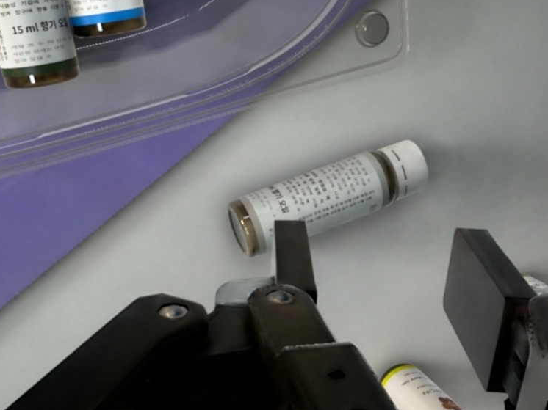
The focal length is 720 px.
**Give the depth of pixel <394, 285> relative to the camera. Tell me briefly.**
Close to 32.2 centimeters.

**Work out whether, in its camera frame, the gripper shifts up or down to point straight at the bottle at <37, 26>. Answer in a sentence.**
Nudge it up.

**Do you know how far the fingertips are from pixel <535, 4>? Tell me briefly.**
About 18.6 centimeters straight-line.

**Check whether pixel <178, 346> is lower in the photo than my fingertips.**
Yes.

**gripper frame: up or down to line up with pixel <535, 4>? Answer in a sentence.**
Go up.

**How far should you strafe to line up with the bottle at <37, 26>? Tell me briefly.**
About 9.4 centimeters to the left.

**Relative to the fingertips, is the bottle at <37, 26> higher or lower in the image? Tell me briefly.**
The bottle at <37, 26> is higher in the image.

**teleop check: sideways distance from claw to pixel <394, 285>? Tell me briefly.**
3.4 centimeters to the right or so.

